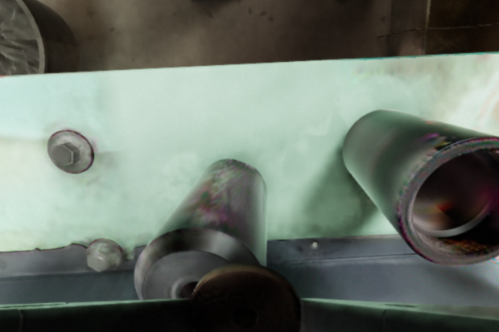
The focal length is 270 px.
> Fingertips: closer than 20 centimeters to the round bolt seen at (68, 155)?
Yes.
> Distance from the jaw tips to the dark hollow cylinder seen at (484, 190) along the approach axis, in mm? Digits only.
37
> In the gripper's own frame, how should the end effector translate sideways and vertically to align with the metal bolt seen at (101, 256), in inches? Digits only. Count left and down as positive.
[4.8, 0.5]
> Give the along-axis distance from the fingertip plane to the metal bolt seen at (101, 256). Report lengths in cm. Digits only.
12.3
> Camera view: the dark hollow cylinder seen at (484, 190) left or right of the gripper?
right
